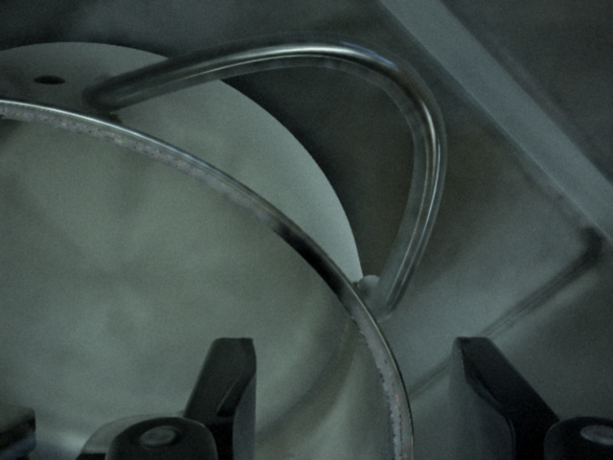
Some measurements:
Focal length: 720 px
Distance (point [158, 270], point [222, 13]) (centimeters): 6.3
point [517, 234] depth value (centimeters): 17.1
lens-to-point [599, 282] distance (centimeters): 16.8
